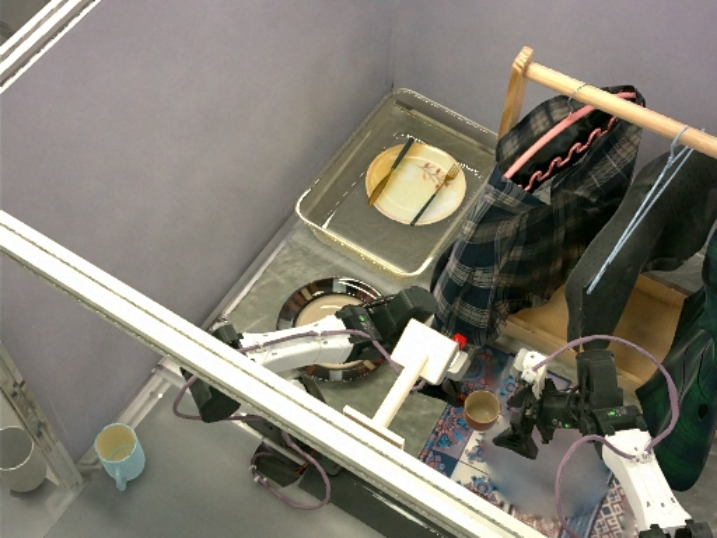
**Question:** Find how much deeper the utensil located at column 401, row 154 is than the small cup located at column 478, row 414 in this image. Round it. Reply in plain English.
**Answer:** 0.4 meters, approximately.

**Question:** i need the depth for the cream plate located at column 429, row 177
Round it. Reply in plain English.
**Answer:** Somewhere near 2.2 meters.

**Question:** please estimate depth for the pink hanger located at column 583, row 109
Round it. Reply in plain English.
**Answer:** That's 1.7 meters.

